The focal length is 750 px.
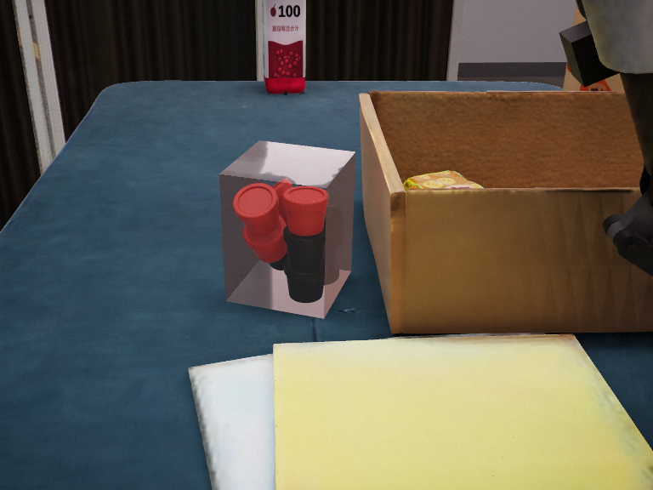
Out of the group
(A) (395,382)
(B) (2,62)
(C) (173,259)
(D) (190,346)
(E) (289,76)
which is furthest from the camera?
(B) (2,62)

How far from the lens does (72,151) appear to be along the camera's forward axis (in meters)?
0.876

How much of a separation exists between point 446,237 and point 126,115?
0.634 metres

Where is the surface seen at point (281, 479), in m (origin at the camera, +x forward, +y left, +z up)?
(0.401, 0.024, -0.126)

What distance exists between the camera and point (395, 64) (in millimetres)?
1854

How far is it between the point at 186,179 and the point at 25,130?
23.31 inches

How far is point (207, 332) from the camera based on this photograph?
54.2cm

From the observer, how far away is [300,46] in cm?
108.0

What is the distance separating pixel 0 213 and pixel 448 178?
2.810 ft

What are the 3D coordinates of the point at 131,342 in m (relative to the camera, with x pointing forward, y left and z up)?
(0.529, 0.138, -0.069)

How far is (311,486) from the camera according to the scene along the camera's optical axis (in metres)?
0.397

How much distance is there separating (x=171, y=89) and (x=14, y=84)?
29.1cm

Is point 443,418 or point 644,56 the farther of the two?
point 443,418

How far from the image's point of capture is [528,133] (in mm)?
738

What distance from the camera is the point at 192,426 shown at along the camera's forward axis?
1.479 ft

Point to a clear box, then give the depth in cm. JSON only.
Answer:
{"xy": [308, 189], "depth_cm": 51.7}

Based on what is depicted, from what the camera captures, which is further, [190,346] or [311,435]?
[190,346]

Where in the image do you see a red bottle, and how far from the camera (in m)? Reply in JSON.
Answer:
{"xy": [278, 25], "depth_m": 1.062}

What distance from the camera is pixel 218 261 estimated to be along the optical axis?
0.639m
